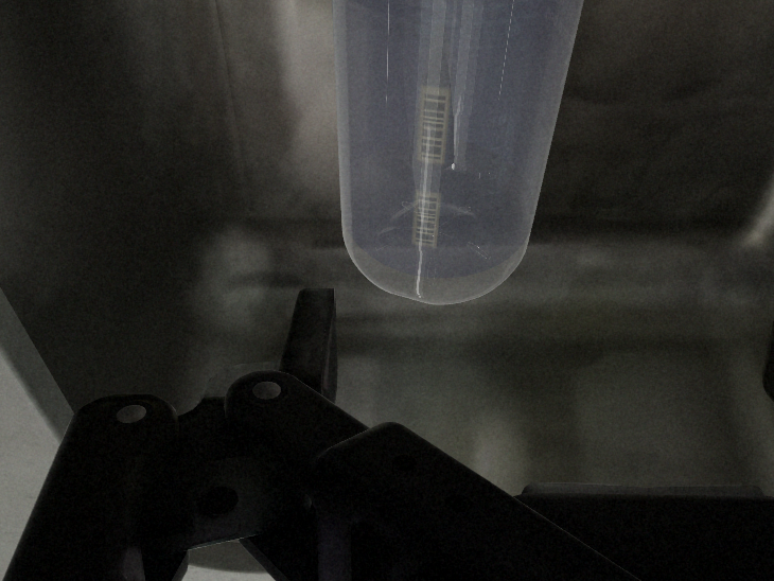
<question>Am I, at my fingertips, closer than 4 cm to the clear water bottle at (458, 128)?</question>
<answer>No.</answer>
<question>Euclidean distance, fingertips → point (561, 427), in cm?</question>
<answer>Approx. 18.1 cm.</answer>
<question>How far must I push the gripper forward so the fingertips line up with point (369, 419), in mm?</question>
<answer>Approx. 131 mm.</answer>
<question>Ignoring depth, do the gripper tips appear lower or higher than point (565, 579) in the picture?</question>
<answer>Higher.</answer>
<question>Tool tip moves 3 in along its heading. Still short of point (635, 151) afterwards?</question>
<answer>Yes.</answer>
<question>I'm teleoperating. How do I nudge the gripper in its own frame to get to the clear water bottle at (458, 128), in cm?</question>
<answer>Left by 1.3 cm, up by 2.0 cm, forward by 7.0 cm.</answer>
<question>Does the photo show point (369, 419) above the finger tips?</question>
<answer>No.</answer>
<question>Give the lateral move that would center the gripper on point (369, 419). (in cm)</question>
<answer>Left by 3.9 cm.</answer>
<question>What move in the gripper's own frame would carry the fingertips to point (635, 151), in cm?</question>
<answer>Right by 6.8 cm, down by 1.2 cm, forward by 16.9 cm.</answer>
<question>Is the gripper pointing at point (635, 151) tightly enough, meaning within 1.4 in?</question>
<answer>No.</answer>
